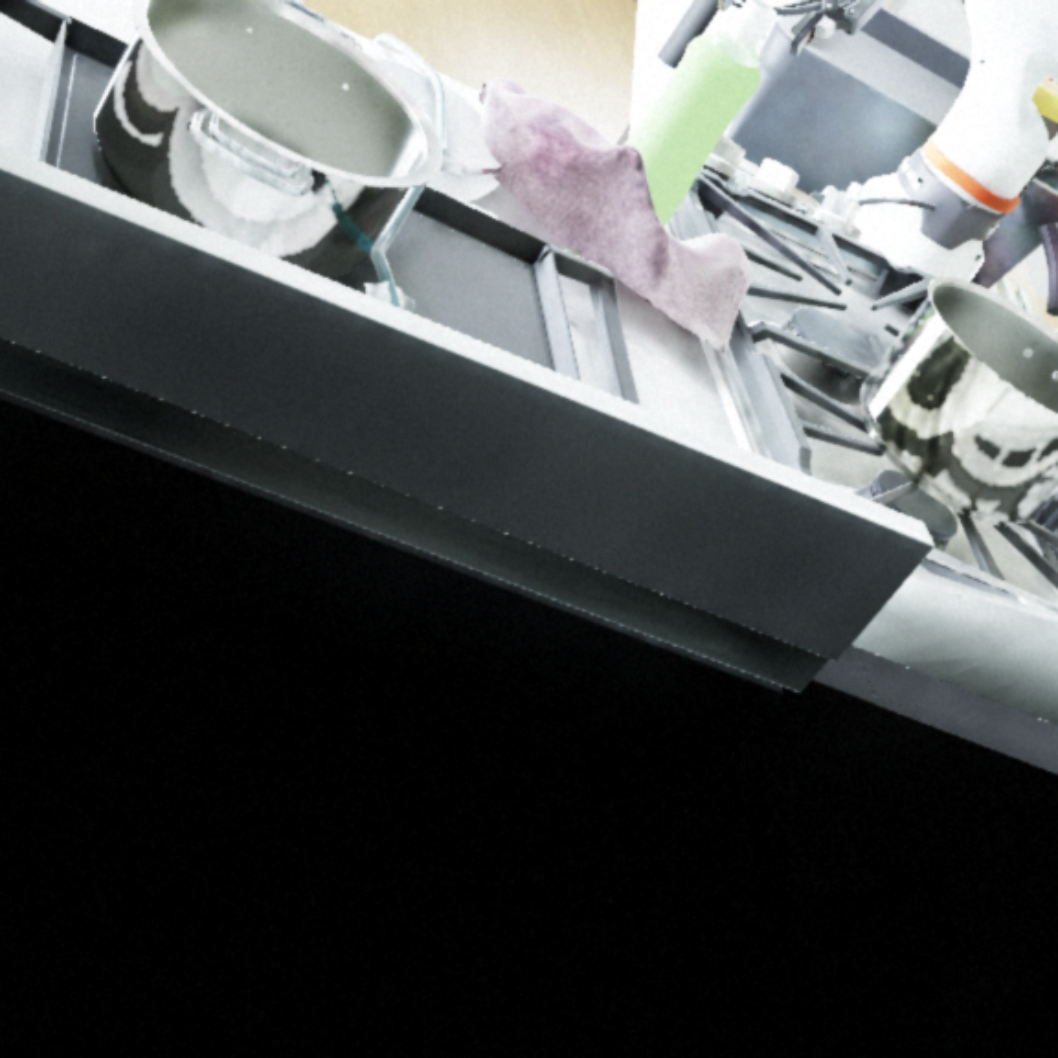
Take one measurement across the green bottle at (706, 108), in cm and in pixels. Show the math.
True size ≈ 6.0 cm
Opposite edges: (668, 82), (730, 124)
Size in the image = sqrt((730 - 668)^2 + (124 - 82)^2) = 75 px
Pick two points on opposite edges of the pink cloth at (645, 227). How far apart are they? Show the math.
True size ≈ 23.9 cm
Opposite edges: (483, 117), (745, 295)
Size in the image = sqrt((745 - 483)^2 + (295 - 117)^2) = 317 px
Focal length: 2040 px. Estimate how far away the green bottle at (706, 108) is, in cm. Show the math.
Distance from the camera = focal length * true size / size in the image = 2040 * 6.0 / 75 = 163.2 cm
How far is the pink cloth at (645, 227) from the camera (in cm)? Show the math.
Distance from the camera = focal length * true size / size in the image = 2040 * 23.9 / 317 = 153.8 cm
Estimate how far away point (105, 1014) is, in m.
1.446
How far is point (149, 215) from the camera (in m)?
1.074
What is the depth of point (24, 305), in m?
1.084
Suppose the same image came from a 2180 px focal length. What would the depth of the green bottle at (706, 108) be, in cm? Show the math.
Distance from the camera = focal length * true size / size in the image = 2180 * 6.0 / 75 = 174.4 cm
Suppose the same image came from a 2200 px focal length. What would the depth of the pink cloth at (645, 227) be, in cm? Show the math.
Distance from the camera = focal length * true size / size in the image = 2200 * 23.9 / 317 = 165.9 cm
